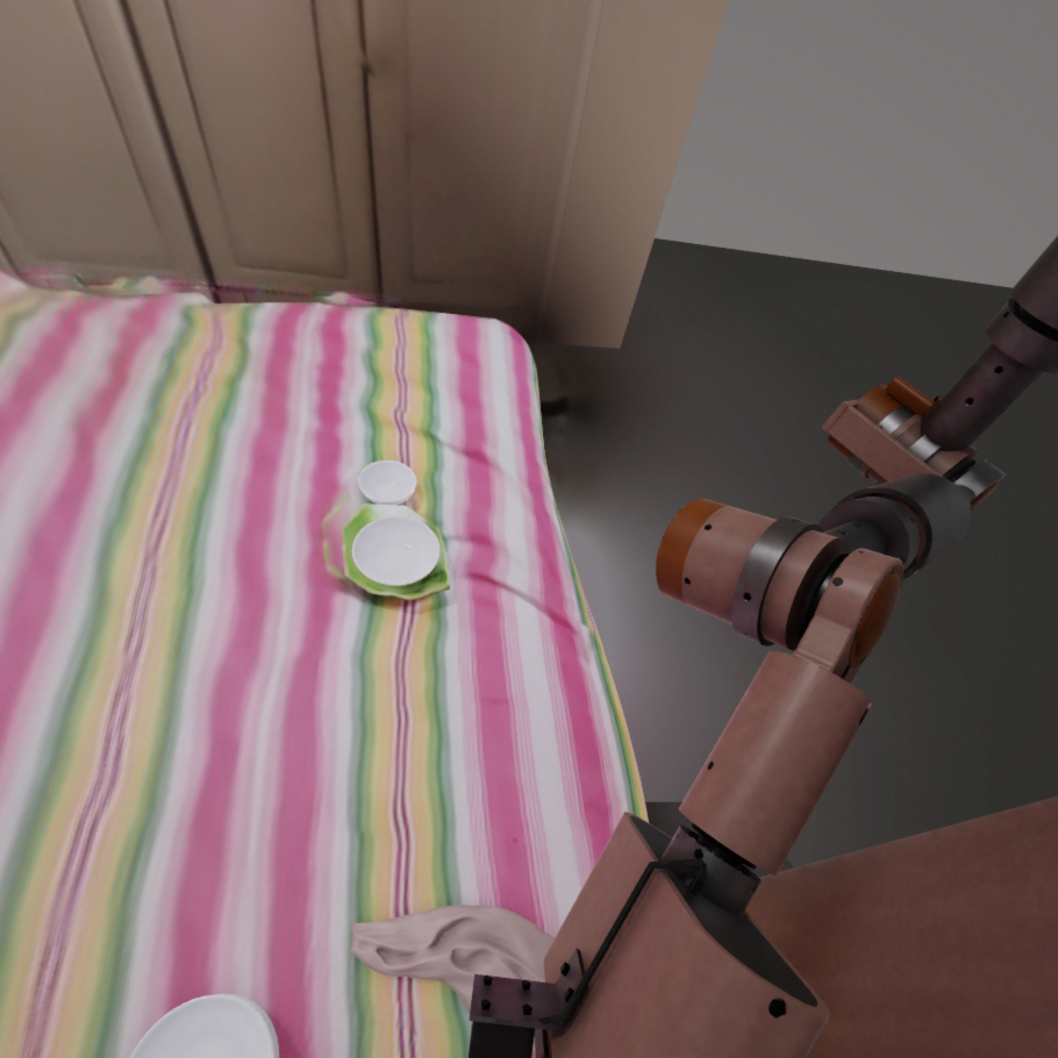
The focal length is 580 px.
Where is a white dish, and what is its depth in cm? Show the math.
Pixel: (384, 551)
Edges: (352, 551), (439, 551)
Size in the image = 439 - 352 = 87 px
Actual size ≈ 7.7 cm
Depth = focal length × actual size / size in the image = 580 × 7.7 / 87 = 51.3 cm
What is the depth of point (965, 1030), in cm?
29.0
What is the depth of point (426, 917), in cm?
39.6
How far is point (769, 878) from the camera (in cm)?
55.0
